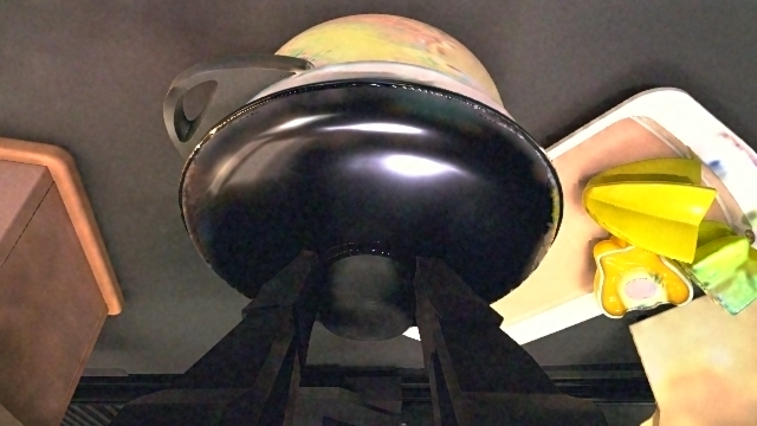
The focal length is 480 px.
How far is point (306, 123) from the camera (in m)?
0.110
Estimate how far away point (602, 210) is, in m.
0.220
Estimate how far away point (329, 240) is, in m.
0.134
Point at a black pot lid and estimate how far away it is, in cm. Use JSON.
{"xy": [376, 194], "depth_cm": 12.1}
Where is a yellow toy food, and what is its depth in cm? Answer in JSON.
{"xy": [653, 195], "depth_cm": 20.7}
